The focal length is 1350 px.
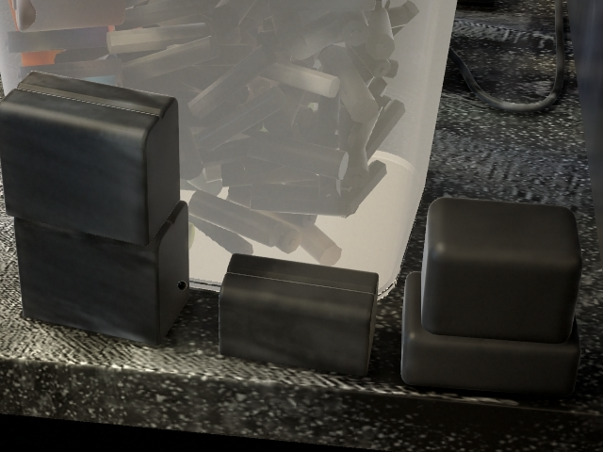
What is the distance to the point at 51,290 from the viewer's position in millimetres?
644

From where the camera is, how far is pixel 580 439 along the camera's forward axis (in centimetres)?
62.4

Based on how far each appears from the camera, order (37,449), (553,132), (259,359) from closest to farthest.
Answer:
(259,359) < (37,449) < (553,132)

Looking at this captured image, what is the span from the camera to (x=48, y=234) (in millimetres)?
626

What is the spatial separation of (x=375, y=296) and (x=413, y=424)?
62 mm

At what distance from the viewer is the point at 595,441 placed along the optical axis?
2.046 ft

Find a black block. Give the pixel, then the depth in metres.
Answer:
[462, 333], 0.608 metres

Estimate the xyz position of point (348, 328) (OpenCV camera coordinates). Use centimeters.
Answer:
(2.1, 4.6, 61.5)

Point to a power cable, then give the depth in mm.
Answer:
(560, 34), 924 mm

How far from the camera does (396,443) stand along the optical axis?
63.8 centimetres

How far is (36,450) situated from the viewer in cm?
68.4

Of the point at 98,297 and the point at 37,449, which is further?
the point at 37,449

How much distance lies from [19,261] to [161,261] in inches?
2.82

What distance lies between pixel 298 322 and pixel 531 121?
0.28 meters

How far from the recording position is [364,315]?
2.005 ft

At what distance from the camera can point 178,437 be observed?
668 mm

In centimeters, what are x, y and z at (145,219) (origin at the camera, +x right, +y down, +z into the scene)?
(-6.9, -0.3, 59.8)

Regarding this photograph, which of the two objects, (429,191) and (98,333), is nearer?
(98,333)

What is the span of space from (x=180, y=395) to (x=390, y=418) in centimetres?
9.9
